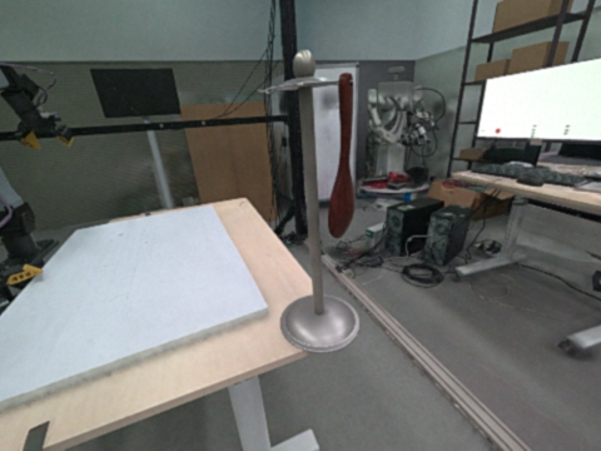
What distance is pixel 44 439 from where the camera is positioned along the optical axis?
326mm

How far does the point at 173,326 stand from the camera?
0.474 meters

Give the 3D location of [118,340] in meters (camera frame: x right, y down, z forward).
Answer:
(-0.322, 0.201, 0.450)

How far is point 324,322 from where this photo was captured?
0.464m

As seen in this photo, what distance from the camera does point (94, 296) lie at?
57.3 centimetres

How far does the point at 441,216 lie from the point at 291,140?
1138 millimetres

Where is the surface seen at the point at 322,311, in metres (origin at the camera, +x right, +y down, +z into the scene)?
(0.038, 0.158, 0.478)

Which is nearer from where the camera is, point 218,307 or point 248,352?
point 248,352

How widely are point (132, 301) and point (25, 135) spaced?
0.840m

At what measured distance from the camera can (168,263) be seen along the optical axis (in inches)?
27.19

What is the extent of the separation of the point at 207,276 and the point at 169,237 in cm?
32.5

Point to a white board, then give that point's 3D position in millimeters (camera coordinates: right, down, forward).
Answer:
[39,340], at (-473, 207, 459)

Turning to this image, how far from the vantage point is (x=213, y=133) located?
234.3 cm

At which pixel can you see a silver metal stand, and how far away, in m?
(334, 327), 0.457 m

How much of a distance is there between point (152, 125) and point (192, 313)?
4.875 ft

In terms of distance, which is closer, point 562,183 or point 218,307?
point 218,307

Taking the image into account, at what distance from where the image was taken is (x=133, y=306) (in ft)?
1.748

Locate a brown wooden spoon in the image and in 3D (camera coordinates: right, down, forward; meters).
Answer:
(342,209), at (0.055, -0.021, 0.353)

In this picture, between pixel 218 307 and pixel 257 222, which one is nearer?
pixel 218 307

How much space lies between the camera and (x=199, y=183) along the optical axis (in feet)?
7.934
